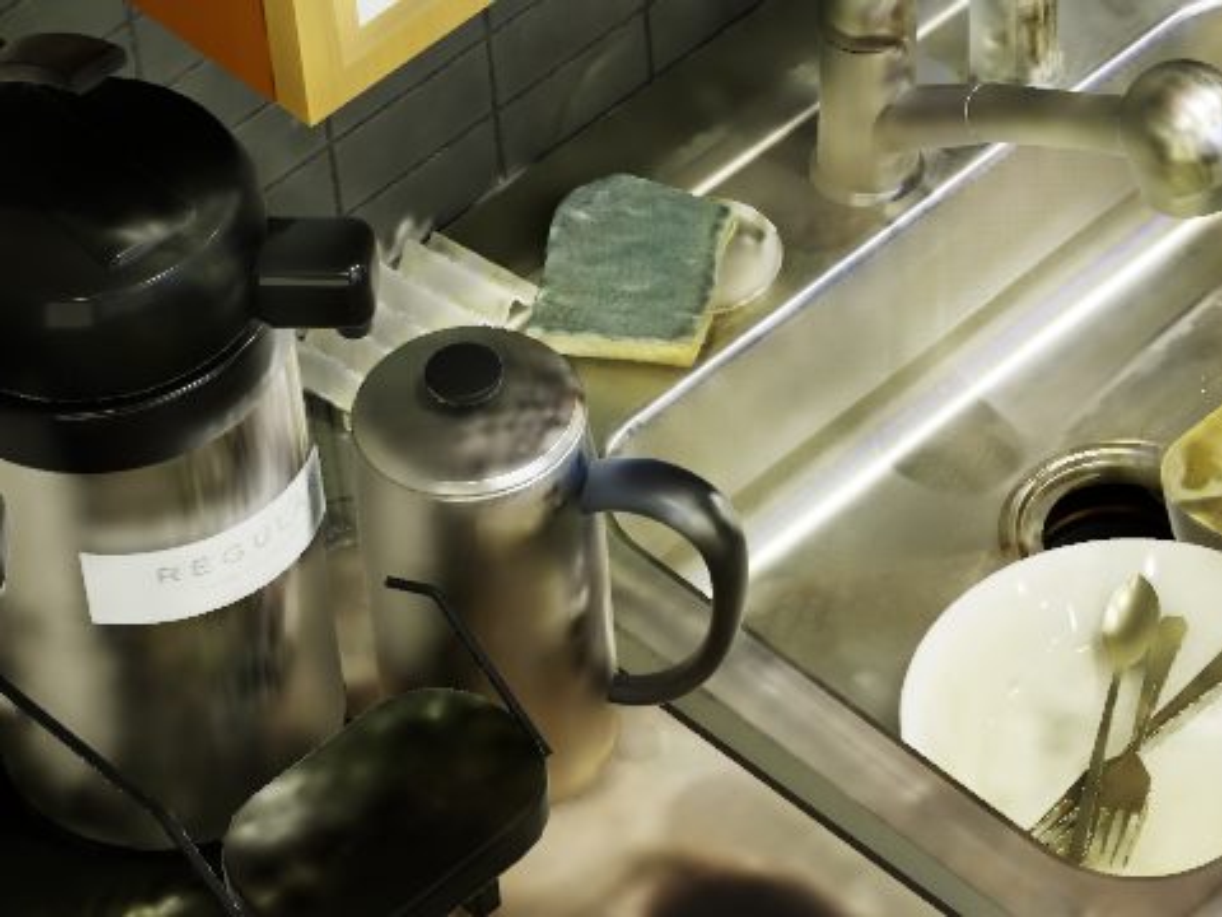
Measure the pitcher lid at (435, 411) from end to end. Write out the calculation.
Physical size ≈ 9.5 cm
Endpoints: (351, 411), (582, 411)
Apparent size = 582 - 351 = 231 px
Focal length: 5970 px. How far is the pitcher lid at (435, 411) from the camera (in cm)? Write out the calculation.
Depth = focal length · physical size / apparent size = 5970 · 9.5 / 231 = 245.5 cm
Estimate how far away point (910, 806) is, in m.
2.572
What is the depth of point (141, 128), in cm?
233.0
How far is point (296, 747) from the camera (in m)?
2.488
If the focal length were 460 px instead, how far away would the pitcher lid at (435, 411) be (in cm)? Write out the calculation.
Depth = focal length · physical size / apparent size = 460 · 9.5 / 231 = 18.9 cm
